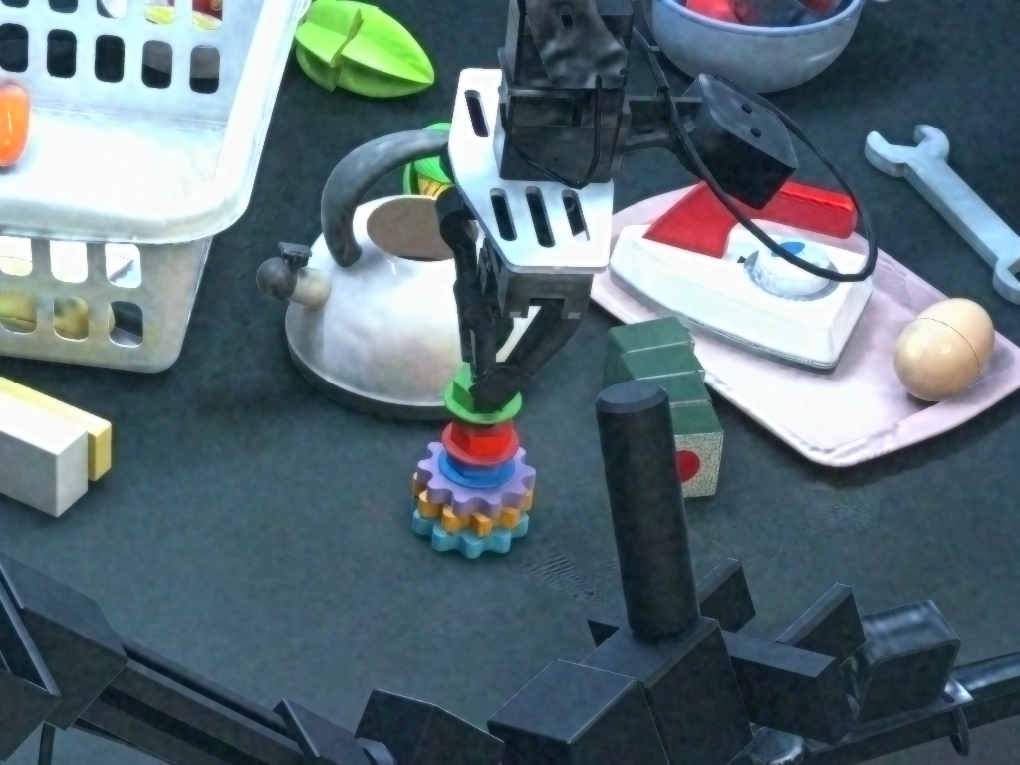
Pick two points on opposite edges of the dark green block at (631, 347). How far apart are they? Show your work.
True size ≈ 4.0 cm
Opposite edges: (604, 359), (683, 326)
Size in the image = √((683 − 604)² + (359 − 326)²) = 86 px
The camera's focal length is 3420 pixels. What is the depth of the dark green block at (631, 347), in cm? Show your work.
Distance from the camera = focal length × true size ÷ size in the image = 3420 × 4.0 ÷ 86 = 159.1 cm
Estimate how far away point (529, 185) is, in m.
1.423
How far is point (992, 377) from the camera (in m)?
1.647
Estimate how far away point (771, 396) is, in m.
1.637
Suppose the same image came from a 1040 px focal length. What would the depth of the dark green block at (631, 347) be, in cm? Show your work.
Distance from the camera = focal length × true size ÷ size in the image = 1040 × 4.0 ÷ 86 = 48.4 cm
